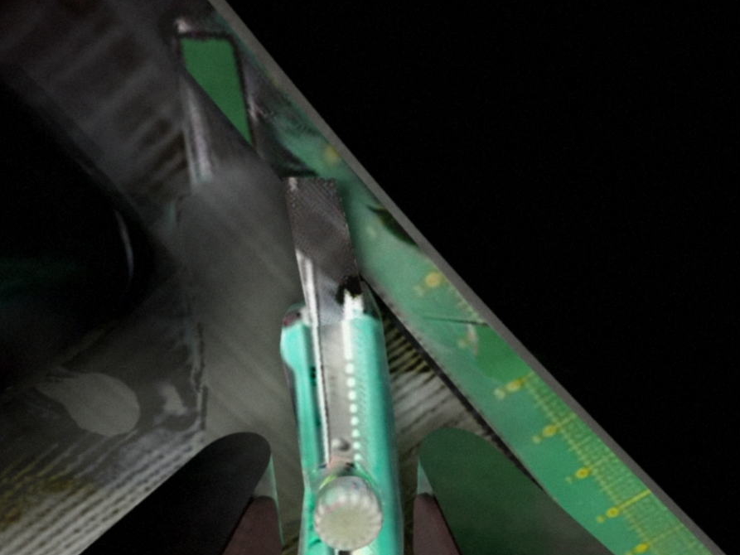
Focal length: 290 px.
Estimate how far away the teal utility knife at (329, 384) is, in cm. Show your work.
True size ≈ 3.3 cm
Opposite edges: (288, 387), (390, 380)
Size in the image = √((390 - 288)² + (387 - 380)²) = 102 px
Depth = focal length × true size / size in the image = 290 × 3.3 / 102 = 9.4 cm
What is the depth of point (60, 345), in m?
0.093
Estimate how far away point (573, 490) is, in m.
0.116
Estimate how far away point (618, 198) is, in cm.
3.2
